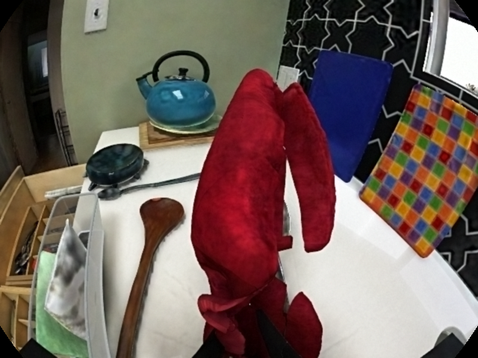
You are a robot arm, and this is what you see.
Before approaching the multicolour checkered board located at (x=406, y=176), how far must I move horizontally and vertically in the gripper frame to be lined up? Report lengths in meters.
To center the multicolour checkered board located at (x=406, y=176) on the tool axis, the gripper moves 0.347 meters to the right and 0.060 meters up.
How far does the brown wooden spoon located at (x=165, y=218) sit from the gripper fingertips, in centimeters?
21.4 centimeters.
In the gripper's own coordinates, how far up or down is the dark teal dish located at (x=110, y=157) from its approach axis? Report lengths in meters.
The up/down move of the end effector in its own frame that lines it up with the dark teal dish located at (x=110, y=157) is 0.092 meters up.
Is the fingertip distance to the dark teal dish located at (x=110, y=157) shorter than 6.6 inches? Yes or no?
No.
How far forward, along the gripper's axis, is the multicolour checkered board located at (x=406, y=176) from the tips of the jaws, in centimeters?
Close to 20.7 centimeters.
